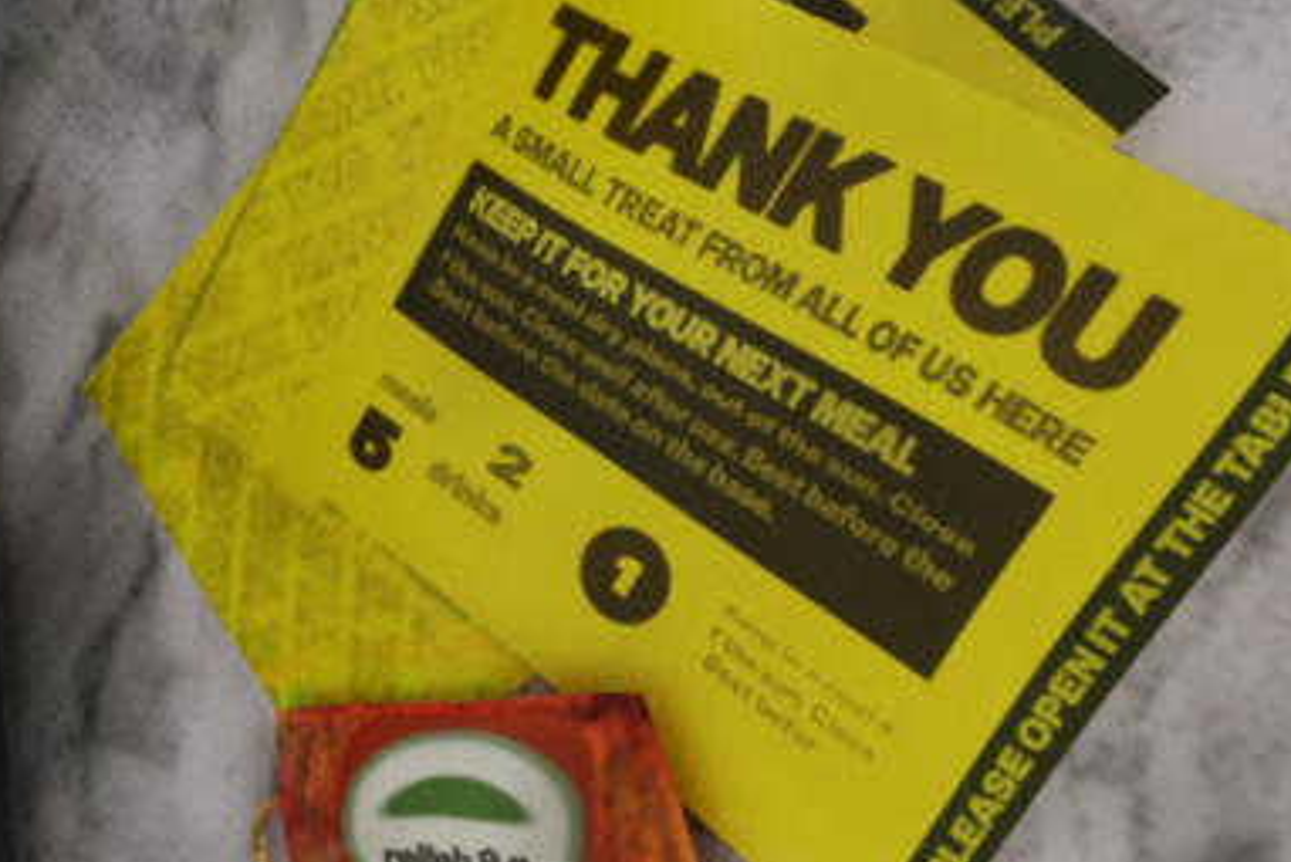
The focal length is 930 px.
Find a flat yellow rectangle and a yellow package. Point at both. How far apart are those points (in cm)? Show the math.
Flat yellow rectangle: pixel (299, 637), depth ≈ 15.0 cm
Yellow package: pixel (795, 539), depth ≈ 12.1 cm
Offset across the image ≈ 7.8 cm
Depth offset = 15.0 − 12.1 = 2.9 cm
Total distance = √(offset across the image² + depth offset²) = √(7.8² + 2.9²) = 8.3 cm
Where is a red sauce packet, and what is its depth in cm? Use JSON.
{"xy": [545, 775], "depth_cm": 12.4}
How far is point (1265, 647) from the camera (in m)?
0.103
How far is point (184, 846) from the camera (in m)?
0.158
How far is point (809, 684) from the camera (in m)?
0.119
